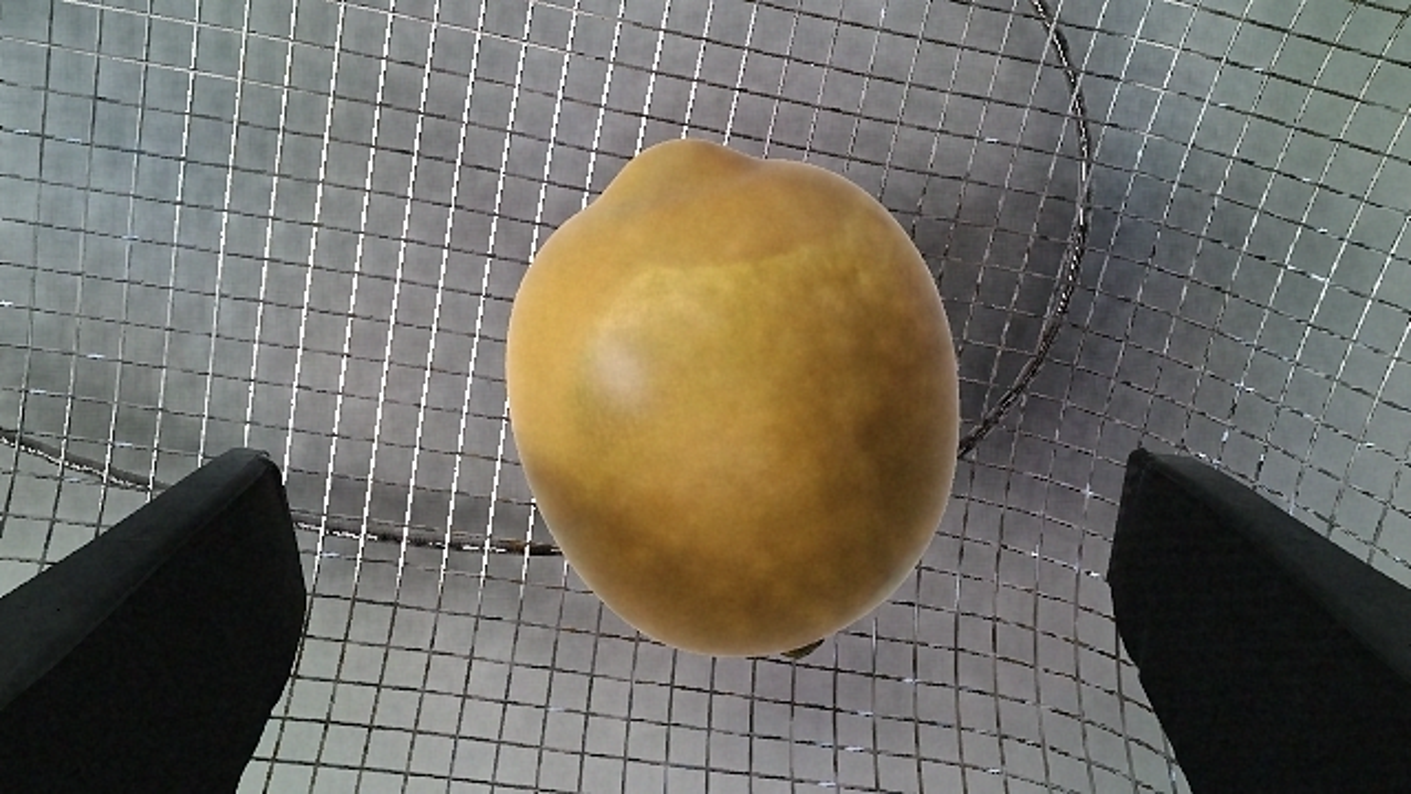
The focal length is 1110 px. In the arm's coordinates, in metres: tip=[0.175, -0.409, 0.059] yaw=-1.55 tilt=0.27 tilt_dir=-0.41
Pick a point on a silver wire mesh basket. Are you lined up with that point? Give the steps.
Silver wire mesh basket: pixel (34, 448)
Where the gripper would land: (675, 412)
Offset right in the picture ≈ -0.095 m
Offset up in the picture ≈ -0.004 m
Picture right, in the arm's axes = (cos(yaw), sin(yaw)) = (cos(-1.55), sin(-1.55)) = (0.021, -1.000)
Picture up, in the arm's axes = (-sin(yaw), cos(yaw)) = (1.000, 0.021)
Move = offset right × picture right + offset up × picture up = -0.095 × (0.021, -1.000) + (-0.004) × (1.000, 0.021) = (-0.006, 0.095) m
Goal = tip + move = (0.175, -0.409) + (-0.006, 0.095) = (0.169, -0.314) m
Length of the move = √((-0.006)² + 0.095²) = 0.095 m
Lined up (within 0.02 m)? 0.095 ≥ 0.02, so no
